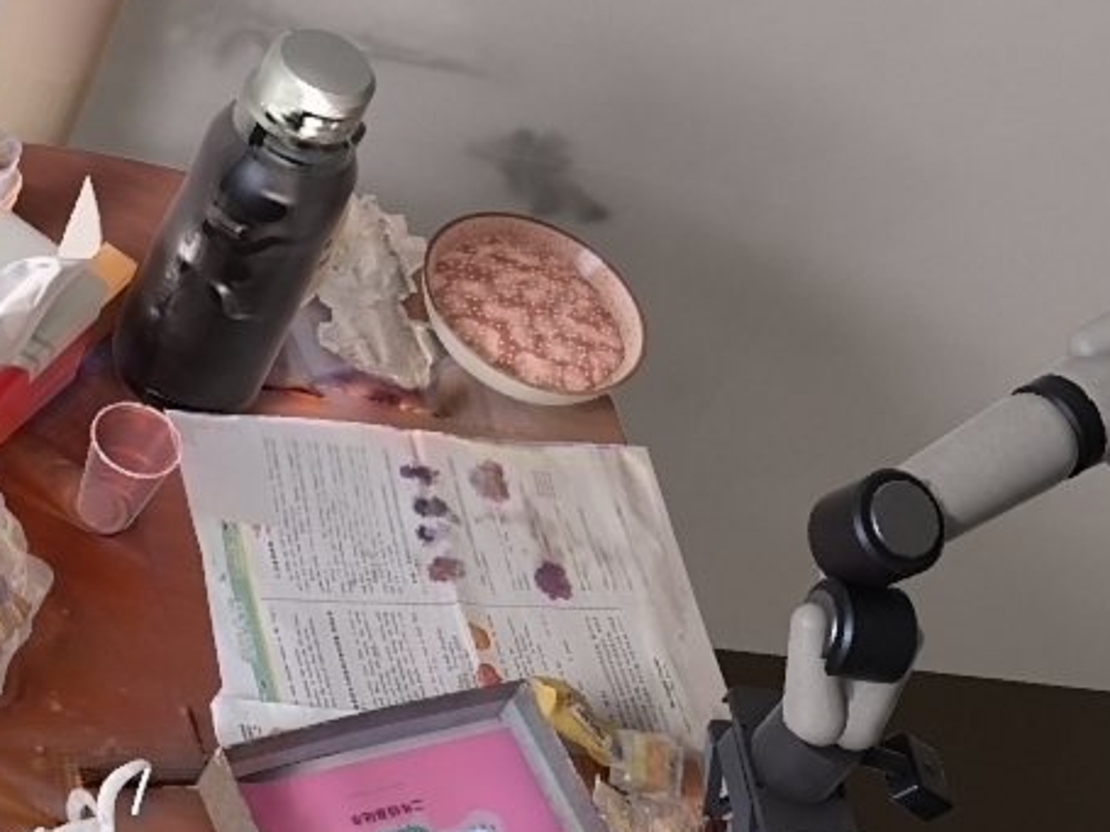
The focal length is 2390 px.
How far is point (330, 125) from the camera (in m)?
1.507
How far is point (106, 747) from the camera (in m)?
1.446
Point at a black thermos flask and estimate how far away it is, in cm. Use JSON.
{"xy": [223, 242], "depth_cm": 155.2}
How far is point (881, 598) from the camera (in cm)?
141.2
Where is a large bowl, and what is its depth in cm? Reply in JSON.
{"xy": [498, 296], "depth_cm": 180.4}
